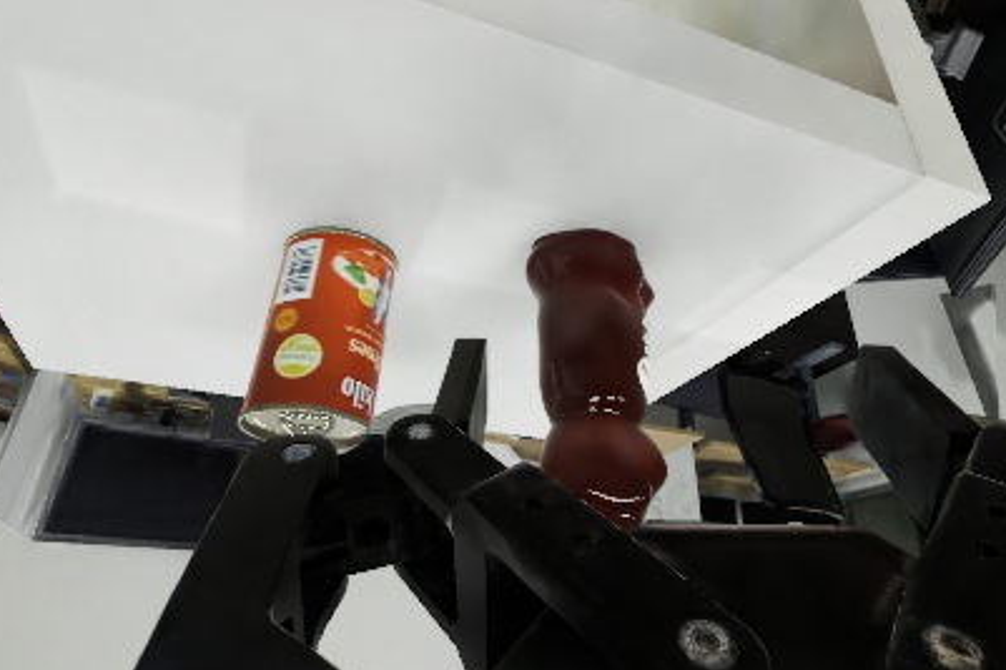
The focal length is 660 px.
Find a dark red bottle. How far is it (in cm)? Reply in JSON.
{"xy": [605, 307], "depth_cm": 26.9}
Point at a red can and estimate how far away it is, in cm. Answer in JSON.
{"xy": [292, 372], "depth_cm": 25.9}
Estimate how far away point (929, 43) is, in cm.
65.2
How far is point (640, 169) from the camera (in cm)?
25.9
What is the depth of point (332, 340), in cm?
27.0
